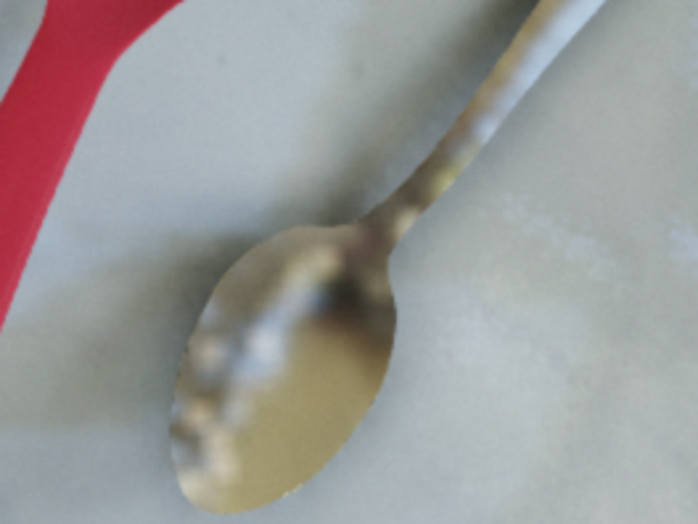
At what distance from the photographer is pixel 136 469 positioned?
0.163 m

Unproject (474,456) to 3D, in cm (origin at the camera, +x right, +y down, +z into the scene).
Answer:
(2.6, 4.1, 18.3)

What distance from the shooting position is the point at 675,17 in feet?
0.577

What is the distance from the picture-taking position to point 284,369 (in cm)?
15.8

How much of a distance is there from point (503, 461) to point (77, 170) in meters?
0.105

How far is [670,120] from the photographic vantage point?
0.180 meters

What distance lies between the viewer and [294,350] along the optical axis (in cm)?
16.0

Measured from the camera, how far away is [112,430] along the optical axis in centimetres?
16.0

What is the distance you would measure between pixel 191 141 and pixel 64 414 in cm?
5.4

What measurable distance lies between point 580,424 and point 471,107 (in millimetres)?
77

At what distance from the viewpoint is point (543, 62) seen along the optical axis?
159 millimetres

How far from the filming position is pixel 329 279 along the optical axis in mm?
163

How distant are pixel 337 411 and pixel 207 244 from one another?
0.038 metres

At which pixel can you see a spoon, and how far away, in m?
[273,345], 0.158 m

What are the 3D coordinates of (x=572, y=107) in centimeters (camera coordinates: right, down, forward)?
(4.3, -3.0, 17.3)
